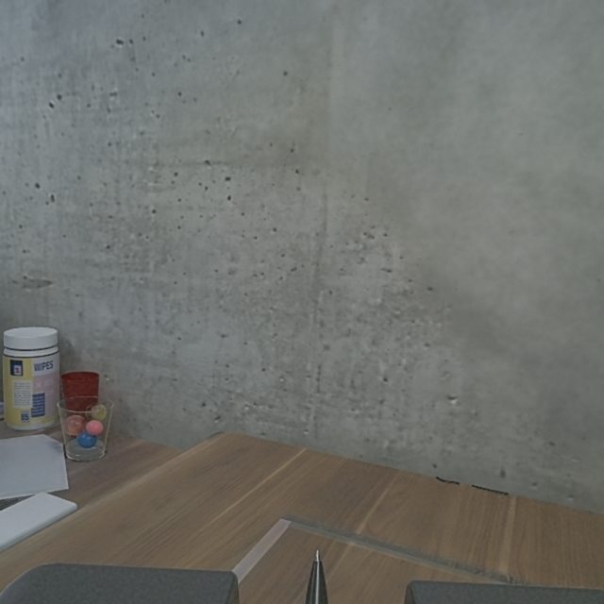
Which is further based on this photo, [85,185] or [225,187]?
[85,185]

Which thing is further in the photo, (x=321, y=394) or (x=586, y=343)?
(x=321, y=394)

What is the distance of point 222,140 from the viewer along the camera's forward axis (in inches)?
37.60

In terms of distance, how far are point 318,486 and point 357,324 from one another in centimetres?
26.6

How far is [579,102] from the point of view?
0.709 meters

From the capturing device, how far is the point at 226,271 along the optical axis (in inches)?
38.35

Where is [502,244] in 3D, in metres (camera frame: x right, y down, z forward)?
(0.296, -0.084, 0.765)

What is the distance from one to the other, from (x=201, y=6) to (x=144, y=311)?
0.591 meters

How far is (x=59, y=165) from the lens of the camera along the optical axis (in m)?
1.136

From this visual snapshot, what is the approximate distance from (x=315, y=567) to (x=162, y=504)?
62.7 centimetres

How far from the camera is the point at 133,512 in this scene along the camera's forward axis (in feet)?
2.241

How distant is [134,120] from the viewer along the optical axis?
1.038 meters

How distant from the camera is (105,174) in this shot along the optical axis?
42.62 inches

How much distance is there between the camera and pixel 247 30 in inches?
36.01

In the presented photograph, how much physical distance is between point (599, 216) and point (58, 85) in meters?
1.078

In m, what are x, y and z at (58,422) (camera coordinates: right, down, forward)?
(-0.547, 0.270, 1.163)
